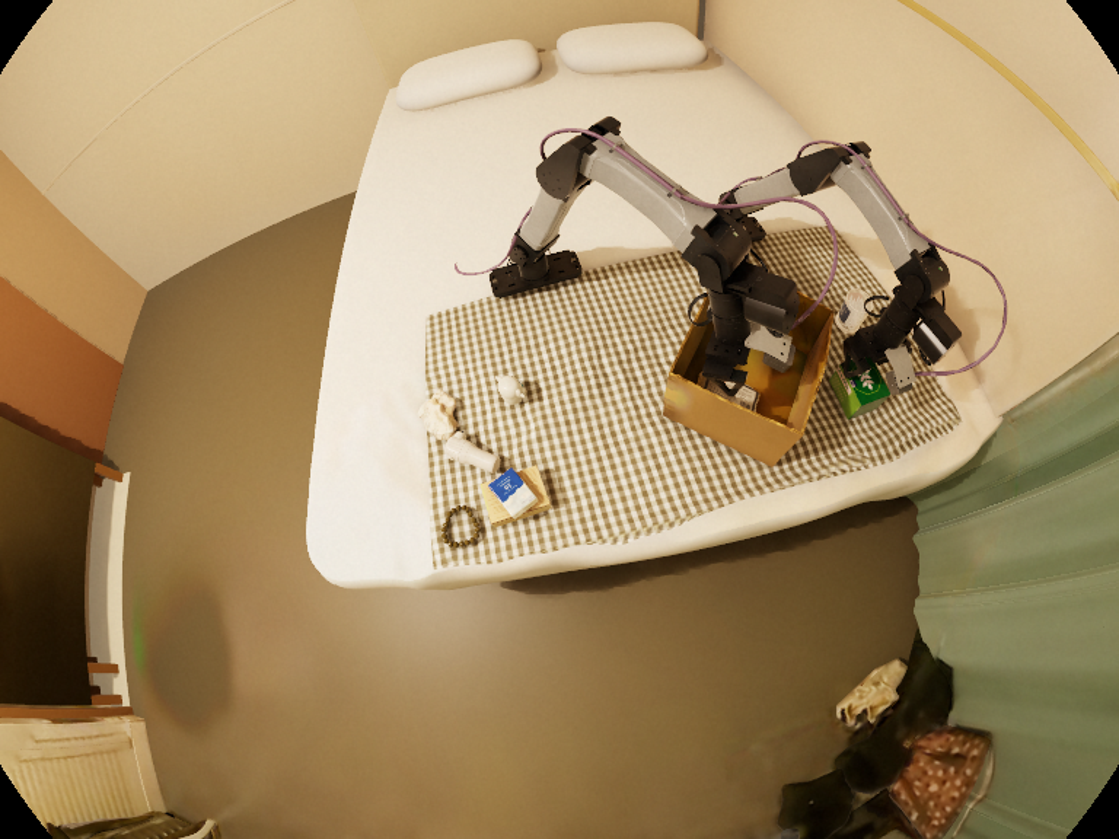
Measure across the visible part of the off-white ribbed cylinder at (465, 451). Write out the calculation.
Physical span: about 10.4 cm
Edge pixels: (448, 439), (493, 472)
Apparent span = sqrt((493 - 448)^2 + (472 - 439)^2) = 56 px
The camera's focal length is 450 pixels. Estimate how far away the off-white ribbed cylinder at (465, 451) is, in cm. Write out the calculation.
Distance from the camera = focal length * physical span / apparent span = 450 * 10.4 / 56 = 83.6 cm
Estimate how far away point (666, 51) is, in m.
1.290
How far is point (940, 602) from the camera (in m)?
0.950
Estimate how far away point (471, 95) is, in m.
1.386
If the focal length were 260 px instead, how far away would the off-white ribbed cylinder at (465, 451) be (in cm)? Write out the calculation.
Distance from the camera = focal length * physical span / apparent span = 260 * 10.4 / 56 = 48.3 cm
